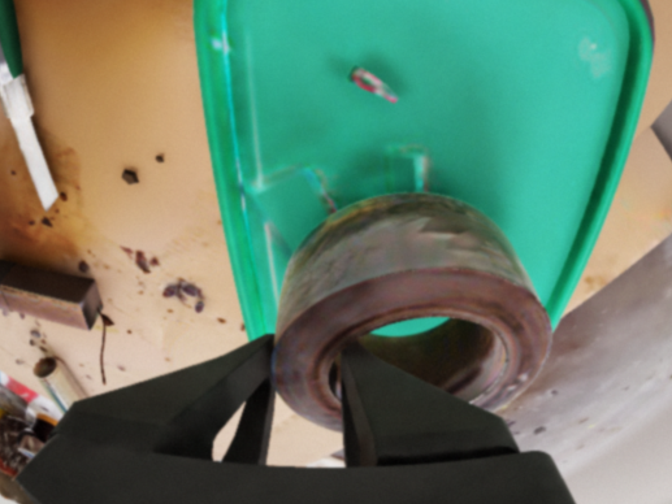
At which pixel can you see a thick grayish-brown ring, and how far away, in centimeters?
(437,248), 8.8 centimeters

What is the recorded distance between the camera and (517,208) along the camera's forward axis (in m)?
0.129

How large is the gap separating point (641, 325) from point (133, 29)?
0.450 metres

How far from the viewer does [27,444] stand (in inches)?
14.12

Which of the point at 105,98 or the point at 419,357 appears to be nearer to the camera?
the point at 419,357

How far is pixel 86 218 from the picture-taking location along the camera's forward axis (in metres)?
0.215

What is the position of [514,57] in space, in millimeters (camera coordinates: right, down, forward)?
(53, -59, 97)

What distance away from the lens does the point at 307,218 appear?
13.3 centimetres

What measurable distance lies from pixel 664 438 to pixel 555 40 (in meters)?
0.827

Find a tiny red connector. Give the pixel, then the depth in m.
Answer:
(373, 86), 0.101 m

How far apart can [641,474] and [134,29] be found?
3.999 ft

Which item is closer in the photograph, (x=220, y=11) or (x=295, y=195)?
(x=220, y=11)

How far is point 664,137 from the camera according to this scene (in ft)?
0.578

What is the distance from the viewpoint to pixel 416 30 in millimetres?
95

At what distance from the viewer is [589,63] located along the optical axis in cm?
9.5

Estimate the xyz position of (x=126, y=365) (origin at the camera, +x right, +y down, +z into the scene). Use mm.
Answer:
(-194, 104, 310)

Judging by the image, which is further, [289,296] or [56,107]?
[56,107]

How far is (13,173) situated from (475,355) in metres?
0.287

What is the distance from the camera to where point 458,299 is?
0.278 feet
